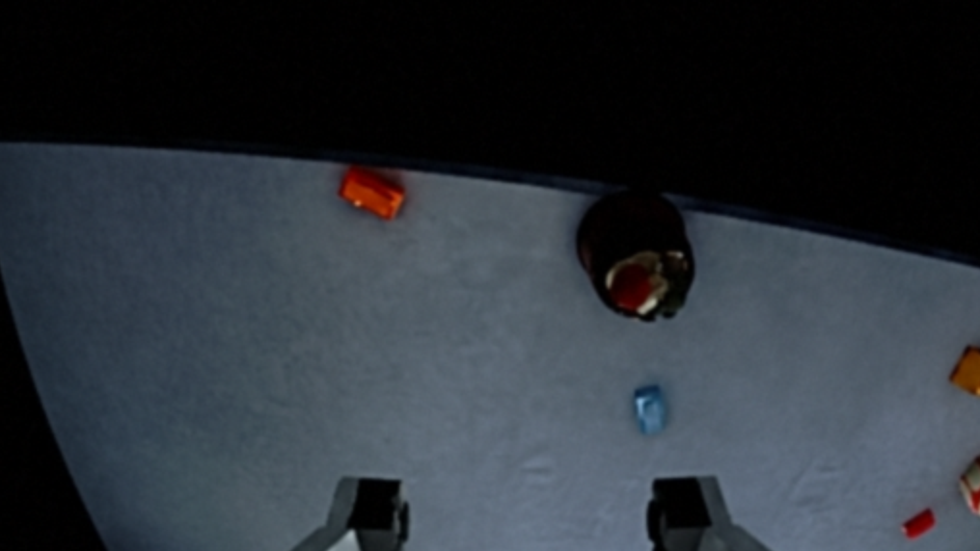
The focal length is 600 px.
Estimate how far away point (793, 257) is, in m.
0.33
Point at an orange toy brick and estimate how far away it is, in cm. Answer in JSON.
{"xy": [977, 372], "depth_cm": 36.3}
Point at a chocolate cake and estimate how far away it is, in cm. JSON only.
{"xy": [639, 236], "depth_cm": 27.8}
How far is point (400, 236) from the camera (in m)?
0.33
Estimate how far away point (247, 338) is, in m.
0.36
